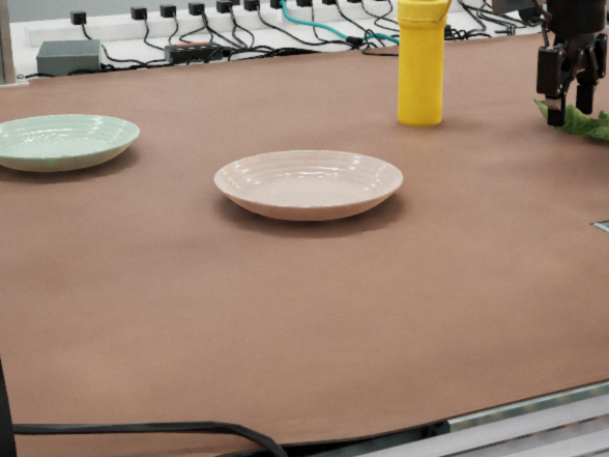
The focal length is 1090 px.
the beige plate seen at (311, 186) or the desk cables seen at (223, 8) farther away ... The desk cables
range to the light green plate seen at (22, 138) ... 1.36 m
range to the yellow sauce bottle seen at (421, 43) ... 1.40 m
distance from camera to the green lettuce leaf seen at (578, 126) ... 1.40 m
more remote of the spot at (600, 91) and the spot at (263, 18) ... The spot at (263, 18)
